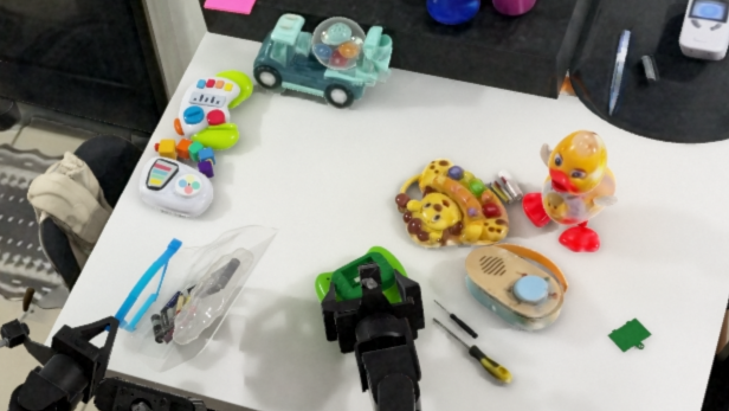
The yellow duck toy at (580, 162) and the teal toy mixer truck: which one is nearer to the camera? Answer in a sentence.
In this photo, of the yellow duck toy at (580, 162) and the teal toy mixer truck, the one closer to the camera is the yellow duck toy.
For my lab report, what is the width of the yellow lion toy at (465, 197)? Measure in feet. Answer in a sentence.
The breadth of the yellow lion toy at (465, 197) is about 0.4 feet.
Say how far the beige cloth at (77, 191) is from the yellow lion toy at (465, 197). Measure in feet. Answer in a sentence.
A string stretched from the beige cloth at (77, 191) to the yellow lion toy at (465, 197) would measure 1.9 feet.
